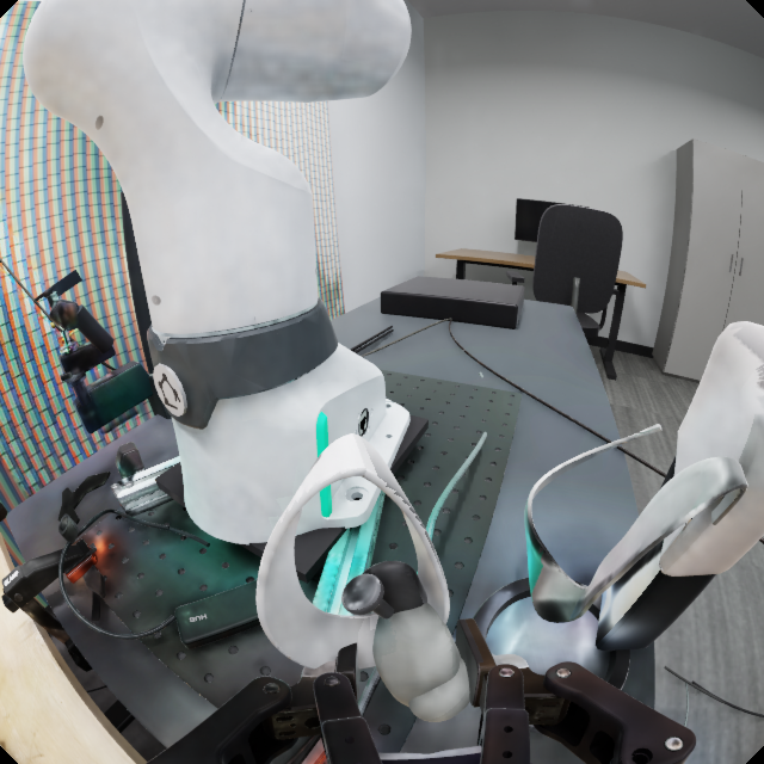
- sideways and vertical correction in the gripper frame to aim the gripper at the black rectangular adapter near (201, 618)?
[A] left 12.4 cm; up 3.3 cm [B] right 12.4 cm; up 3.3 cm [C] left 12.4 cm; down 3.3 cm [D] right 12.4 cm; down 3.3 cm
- C
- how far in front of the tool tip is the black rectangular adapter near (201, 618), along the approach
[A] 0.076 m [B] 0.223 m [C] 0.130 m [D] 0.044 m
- D
